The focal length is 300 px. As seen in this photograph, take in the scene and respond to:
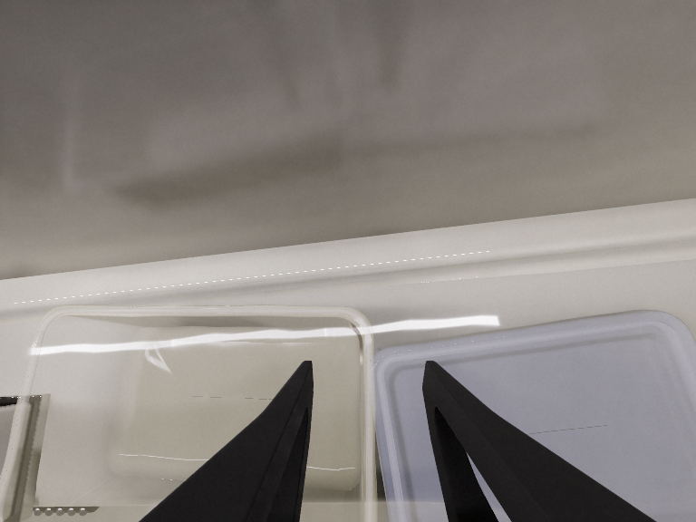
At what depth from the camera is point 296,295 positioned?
0.509 ft

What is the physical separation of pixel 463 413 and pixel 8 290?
0.231 meters

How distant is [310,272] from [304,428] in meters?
0.071

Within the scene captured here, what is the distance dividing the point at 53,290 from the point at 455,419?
0.204 m

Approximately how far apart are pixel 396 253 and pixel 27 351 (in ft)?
0.683

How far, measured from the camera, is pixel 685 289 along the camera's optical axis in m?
0.136

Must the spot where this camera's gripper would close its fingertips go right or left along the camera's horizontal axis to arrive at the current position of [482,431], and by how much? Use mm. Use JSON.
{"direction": "right", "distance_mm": 22}

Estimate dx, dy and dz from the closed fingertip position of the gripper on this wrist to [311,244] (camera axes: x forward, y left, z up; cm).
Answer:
(4.1, 2.6, 4.9)

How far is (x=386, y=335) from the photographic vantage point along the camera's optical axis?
14.6 centimetres

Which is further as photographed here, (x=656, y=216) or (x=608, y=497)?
(x=656, y=216)

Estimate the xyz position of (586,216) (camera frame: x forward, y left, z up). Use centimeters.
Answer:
(13.8, -11.0, 2.1)

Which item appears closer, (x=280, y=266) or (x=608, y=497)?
(x=608, y=497)

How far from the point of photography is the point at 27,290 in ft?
0.528

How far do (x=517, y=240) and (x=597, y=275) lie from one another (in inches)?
1.67

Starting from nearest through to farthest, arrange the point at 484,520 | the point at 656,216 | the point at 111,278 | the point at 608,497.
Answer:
the point at 608,497 → the point at 484,520 → the point at 656,216 → the point at 111,278

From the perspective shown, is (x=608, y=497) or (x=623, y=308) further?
(x=623, y=308)

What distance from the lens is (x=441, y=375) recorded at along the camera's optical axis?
9.2 centimetres

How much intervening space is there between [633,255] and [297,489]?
172 mm

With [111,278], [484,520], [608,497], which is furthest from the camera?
[111,278]

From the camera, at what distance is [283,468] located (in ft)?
0.214

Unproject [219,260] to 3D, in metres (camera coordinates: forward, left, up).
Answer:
(0.153, 0.065, 0.000)

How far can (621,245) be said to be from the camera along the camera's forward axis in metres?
0.135

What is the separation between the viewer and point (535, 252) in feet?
0.452

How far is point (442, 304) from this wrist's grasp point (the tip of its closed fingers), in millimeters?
57

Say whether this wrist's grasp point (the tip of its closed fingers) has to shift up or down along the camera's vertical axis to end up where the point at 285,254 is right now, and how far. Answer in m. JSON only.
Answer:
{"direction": "up", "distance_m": 0.044}

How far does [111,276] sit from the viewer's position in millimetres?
157

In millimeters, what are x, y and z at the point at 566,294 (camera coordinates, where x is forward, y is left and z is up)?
(141, -103, -16)
